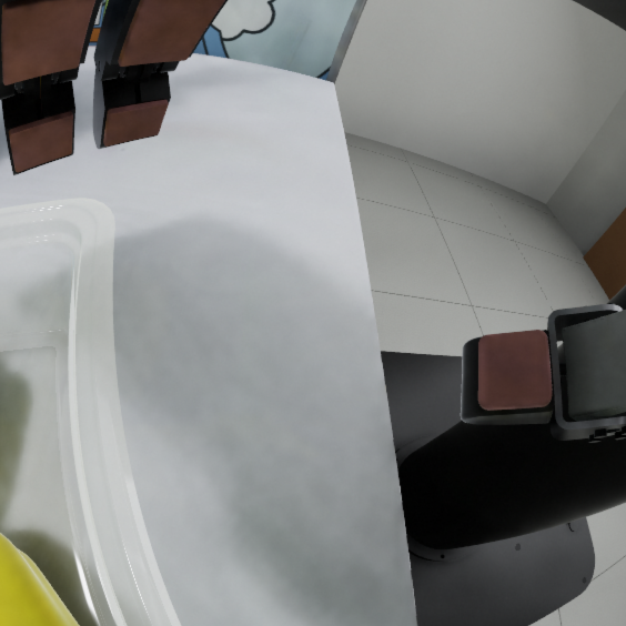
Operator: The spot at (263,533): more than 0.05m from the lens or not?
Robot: yes
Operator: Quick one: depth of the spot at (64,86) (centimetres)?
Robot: 8.3cm
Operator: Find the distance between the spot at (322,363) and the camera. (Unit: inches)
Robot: 6.5in
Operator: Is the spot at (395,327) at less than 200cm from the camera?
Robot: yes
